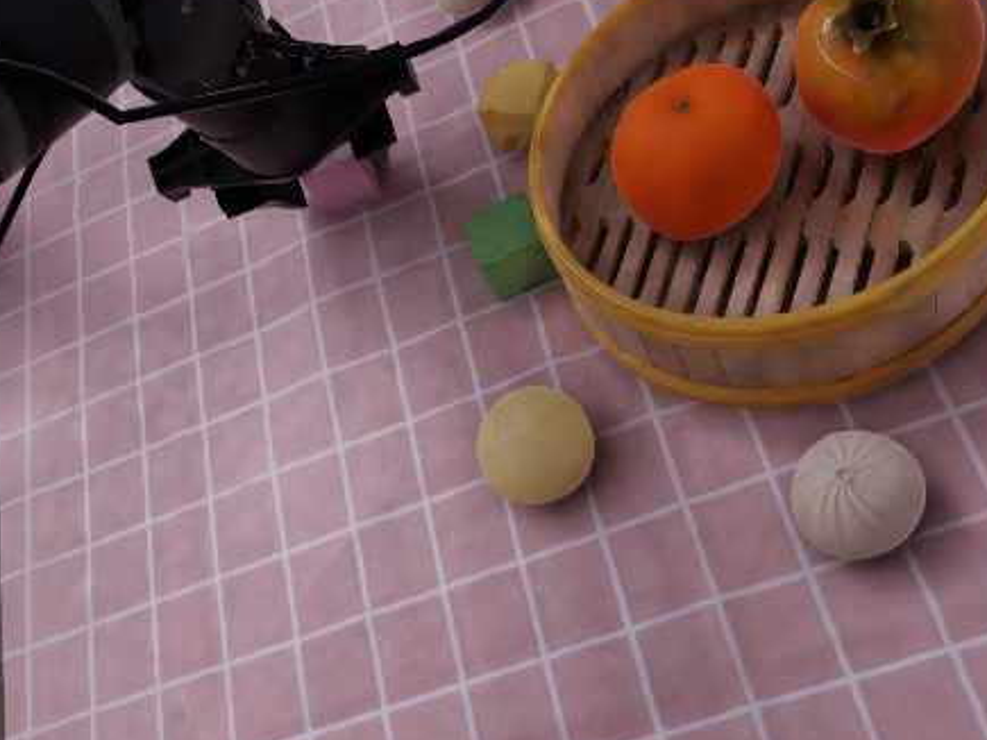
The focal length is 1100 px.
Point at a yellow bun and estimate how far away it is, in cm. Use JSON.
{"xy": [529, 421], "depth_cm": 48.9}
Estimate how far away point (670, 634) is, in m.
0.47
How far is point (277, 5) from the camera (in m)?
0.74
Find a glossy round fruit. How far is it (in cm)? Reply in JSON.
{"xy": [876, 55], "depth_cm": 43.8}
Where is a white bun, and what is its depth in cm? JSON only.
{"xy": [847, 475], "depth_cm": 42.7}
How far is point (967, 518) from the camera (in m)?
0.44
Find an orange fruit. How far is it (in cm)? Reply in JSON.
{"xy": [697, 164], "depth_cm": 46.4}
